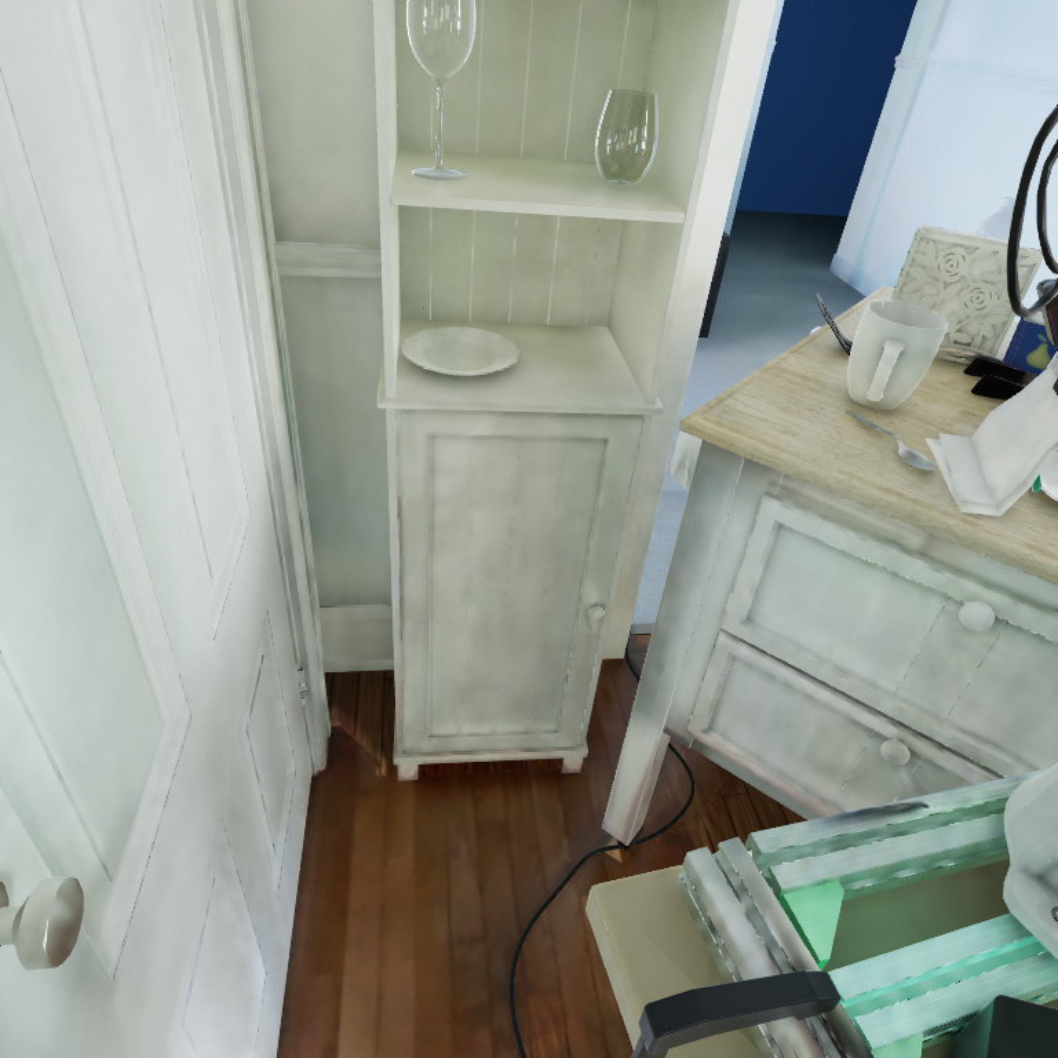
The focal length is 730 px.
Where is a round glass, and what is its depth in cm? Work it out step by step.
Position in the image: (627, 164)
Opposite edges: (626, 89), (626, 185)
Span in the image = 185 - 89 = 96 px
Real span ≈ 12.0 cm
Depth = focal length · real span / span in the image = 730 · 12.0 / 96 = 91.2 cm
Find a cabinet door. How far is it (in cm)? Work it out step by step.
Position in the image: (517, 664)
Opposite edges: (401, 581), (610, 581)
Span in the image = 610 - 401 = 209 px
Real span ≈ 34.1 cm
Depth = focal length · real span / span in the image = 730 · 34.1 / 209 = 119.1 cm
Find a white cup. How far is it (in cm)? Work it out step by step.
Position in the image: (896, 361)
Opposite edges: (872, 407), (911, 304)
Span in the image = √((911 - 872)² + (407 - 304)²) = 110 px
Real span ≈ 13.4 cm
Depth = focal length · real span / span in the image = 730 · 13.4 / 110 = 88.9 cm
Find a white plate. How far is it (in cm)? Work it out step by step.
Position in the image: (458, 342)
Opposite edges: (402, 351), (519, 351)
Span in the image = 519 - 402 = 117 px
Real span ≈ 17.2 cm
Depth = focal length · real span / span in the image = 730 · 17.2 / 117 = 107.3 cm
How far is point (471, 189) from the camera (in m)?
0.877
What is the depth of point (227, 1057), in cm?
81.4
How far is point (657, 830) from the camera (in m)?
1.420
